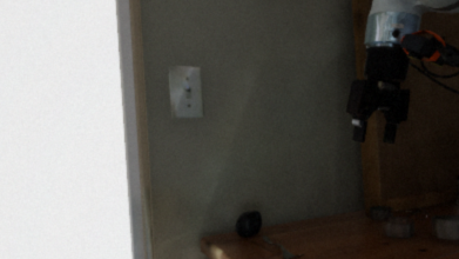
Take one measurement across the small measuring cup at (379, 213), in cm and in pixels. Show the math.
True size ≈ 6.0 cm
Edges: (370, 213), (393, 213)
Size in pixels = 393 - 370 = 23 px
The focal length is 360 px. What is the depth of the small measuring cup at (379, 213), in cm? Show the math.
Distance from the camera = focal length · true size / size in pixels = 360 · 6.0 / 23 = 93.9 cm
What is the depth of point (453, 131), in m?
1.203
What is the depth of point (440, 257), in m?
0.686
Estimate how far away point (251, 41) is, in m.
0.921
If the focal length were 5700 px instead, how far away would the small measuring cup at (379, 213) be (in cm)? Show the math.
Distance from the camera = focal length · true size / size in pixels = 5700 · 6.0 / 23 = 1487.0 cm
